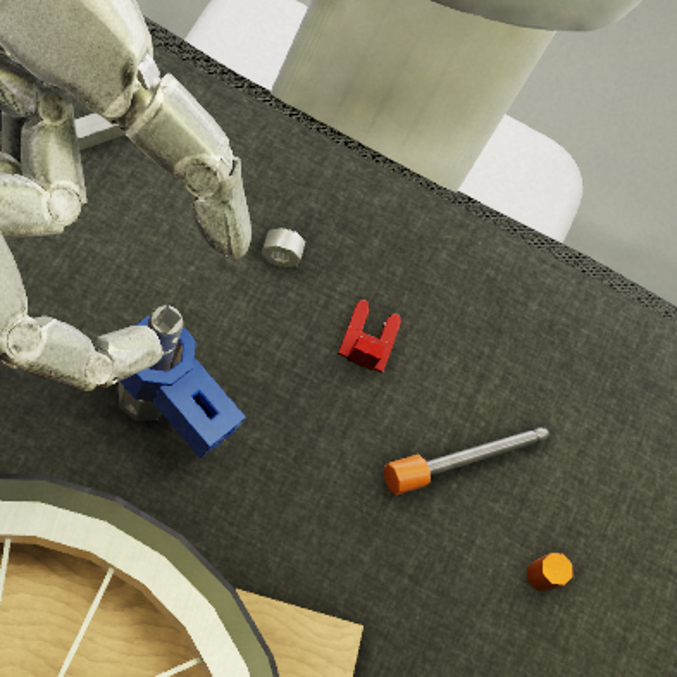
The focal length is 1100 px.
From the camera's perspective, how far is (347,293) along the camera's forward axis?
65.6cm

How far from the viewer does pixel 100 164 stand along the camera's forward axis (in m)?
0.647

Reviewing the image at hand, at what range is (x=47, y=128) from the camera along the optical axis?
1.188 ft

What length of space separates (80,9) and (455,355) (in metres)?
0.376

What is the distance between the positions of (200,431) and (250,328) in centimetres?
11.6

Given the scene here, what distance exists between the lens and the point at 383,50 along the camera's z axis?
0.748 m

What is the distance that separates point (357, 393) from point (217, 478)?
97mm

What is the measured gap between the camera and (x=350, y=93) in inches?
30.24

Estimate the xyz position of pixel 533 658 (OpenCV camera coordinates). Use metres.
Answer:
(0.105, 0.173, 0.598)

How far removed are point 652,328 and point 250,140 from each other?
0.887 feet

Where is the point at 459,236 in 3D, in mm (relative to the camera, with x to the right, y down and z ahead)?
(72, -61, 694)

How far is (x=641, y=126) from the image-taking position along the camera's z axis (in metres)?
1.764

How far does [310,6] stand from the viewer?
75.3 centimetres

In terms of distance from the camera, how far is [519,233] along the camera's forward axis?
0.744 m

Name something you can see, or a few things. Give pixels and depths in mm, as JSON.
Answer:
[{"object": "clip", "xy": [364, 350], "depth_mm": 623}]
